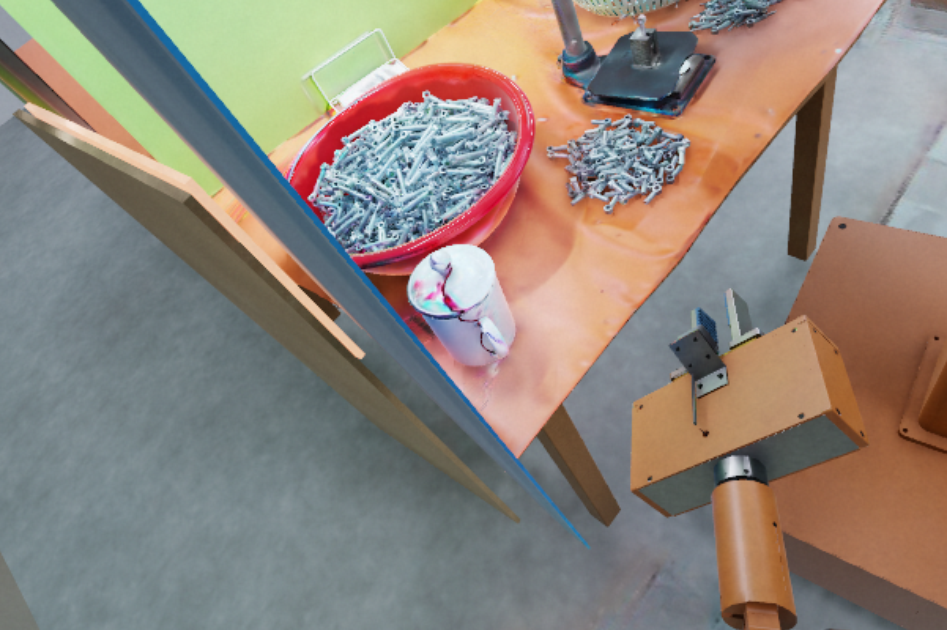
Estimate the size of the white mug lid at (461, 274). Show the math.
Physical size: about 9.1 cm
Edges: (413, 307), (490, 255)
Size in pixels = sqrt((490 - 413)^2 + (307 - 255)^2) = 93 px
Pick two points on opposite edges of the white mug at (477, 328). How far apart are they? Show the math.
Physical size: about 7.8 cm
Edges: (444, 347), (509, 310)
Size in pixels = sqrt((509 - 444)^2 + (347 - 310)^2) = 75 px
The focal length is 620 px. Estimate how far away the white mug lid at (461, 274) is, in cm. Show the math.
Distance from the camera = focal length * physical size / size in pixels = 620 * 9.1 / 93 = 60.7 cm
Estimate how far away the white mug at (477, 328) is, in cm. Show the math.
Distance from the camera = focal length * physical size / size in pixels = 620 * 7.8 / 75 = 64.5 cm
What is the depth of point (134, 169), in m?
0.571
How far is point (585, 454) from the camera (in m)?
0.953
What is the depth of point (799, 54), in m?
0.787
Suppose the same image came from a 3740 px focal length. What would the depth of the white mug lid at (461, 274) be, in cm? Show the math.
Distance from the camera = focal length * physical size / size in pixels = 3740 * 9.1 / 93 = 366.0 cm
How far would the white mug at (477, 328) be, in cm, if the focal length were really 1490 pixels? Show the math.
Distance from the camera = focal length * physical size / size in pixels = 1490 * 7.8 / 75 = 155.0 cm
